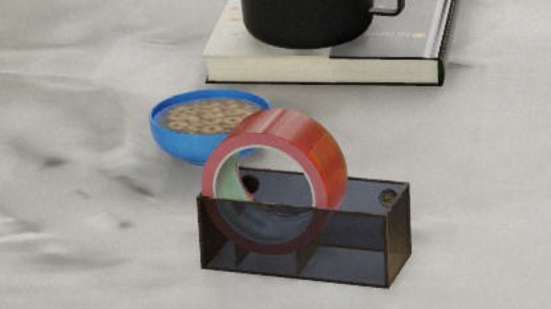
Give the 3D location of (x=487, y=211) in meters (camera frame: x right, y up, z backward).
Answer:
(0.165, -0.044, -1.825)

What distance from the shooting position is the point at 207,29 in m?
2.23

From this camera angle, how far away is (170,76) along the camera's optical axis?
2122mm

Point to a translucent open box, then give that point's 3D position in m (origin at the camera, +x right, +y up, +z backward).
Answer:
(347,231), at (0.052, -0.056, -1.704)

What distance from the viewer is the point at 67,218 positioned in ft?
6.08

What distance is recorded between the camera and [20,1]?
91.47 inches

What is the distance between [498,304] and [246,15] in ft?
1.69

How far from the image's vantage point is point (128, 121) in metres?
2.01

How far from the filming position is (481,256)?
1752mm

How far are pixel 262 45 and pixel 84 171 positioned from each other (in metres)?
0.25

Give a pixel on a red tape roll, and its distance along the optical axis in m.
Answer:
[270,133], 1.701 m

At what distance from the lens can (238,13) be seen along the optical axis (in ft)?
7.16

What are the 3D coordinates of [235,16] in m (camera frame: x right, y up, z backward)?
(-0.037, 0.127, -2.177)

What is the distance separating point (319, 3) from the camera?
2.06 metres

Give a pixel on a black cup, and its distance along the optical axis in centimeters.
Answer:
[308,5], 205.6 centimeters

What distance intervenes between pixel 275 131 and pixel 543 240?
0.749 ft
